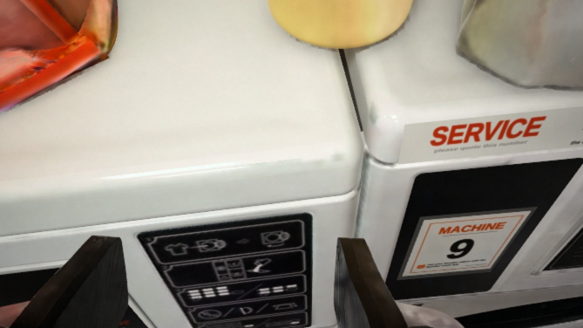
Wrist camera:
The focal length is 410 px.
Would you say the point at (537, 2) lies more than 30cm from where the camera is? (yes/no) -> no
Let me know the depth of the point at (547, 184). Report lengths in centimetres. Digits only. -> 28.1
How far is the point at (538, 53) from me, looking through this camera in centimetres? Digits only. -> 20.2
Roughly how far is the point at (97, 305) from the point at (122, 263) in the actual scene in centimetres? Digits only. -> 1.7
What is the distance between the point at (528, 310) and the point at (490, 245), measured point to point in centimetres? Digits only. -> 69.5
